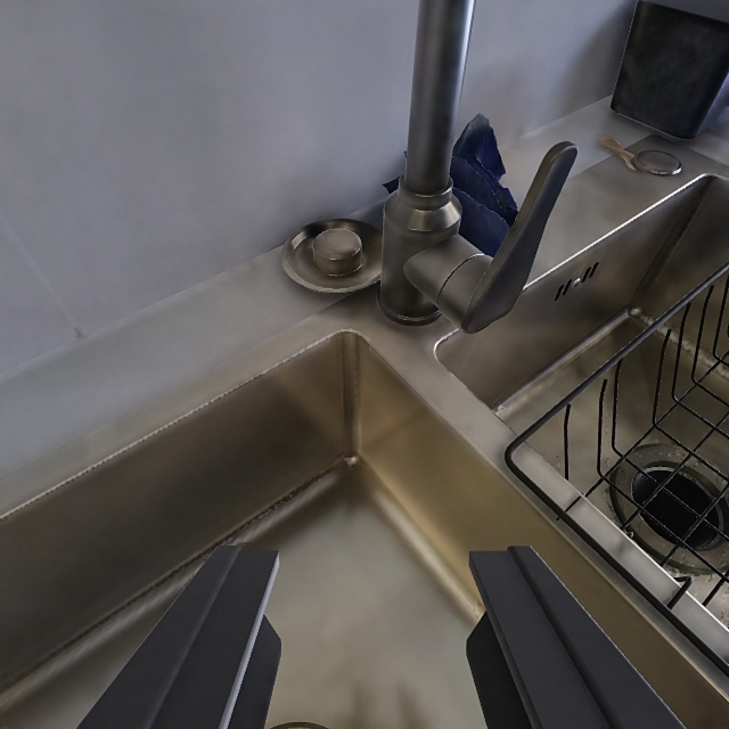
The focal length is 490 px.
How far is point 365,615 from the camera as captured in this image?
0.370m

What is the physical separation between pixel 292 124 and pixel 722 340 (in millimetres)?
464

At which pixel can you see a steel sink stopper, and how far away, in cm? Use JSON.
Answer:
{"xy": [319, 244], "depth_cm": 33.9}

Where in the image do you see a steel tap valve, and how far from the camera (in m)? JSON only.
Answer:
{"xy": [444, 268], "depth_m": 0.262}

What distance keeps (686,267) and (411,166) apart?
383 mm

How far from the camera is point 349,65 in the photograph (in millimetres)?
309

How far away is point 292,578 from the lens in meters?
0.386

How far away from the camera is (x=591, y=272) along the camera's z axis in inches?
15.96

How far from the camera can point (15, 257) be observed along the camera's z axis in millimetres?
260

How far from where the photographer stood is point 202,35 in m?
0.247

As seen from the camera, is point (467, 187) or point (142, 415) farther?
point (467, 187)

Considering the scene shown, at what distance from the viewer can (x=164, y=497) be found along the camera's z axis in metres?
0.314

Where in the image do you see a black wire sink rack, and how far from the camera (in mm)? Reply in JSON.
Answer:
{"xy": [666, 608], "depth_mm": 211}

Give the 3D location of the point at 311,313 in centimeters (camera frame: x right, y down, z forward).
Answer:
(-3.6, -3.4, 32.7)

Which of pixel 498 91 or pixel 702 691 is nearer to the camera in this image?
pixel 702 691

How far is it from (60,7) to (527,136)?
39.6 centimetres

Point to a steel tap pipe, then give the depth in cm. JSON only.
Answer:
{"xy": [433, 44], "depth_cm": 20.0}

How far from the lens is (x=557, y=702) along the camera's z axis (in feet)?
0.190

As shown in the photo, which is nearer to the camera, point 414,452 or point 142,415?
point 142,415

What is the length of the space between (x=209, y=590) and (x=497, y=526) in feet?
0.788

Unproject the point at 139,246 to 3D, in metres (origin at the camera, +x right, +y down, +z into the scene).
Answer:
(-0.138, -0.073, 0.300)
